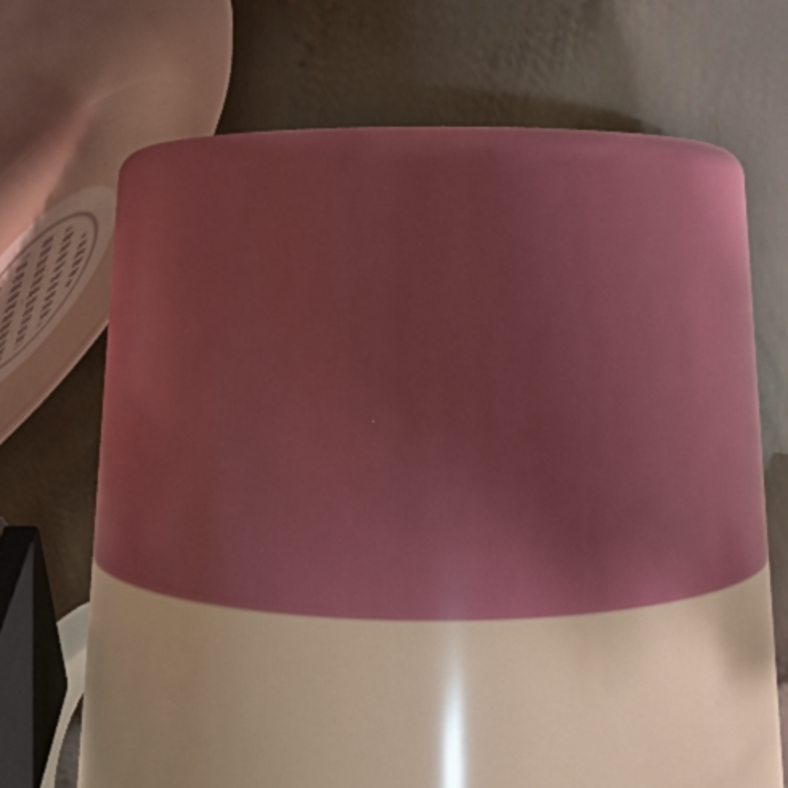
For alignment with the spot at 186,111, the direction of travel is left.
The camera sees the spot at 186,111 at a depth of 15 centimeters.
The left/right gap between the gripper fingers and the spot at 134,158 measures 3 centimeters left.
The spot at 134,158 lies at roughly 13 centimeters from the camera.
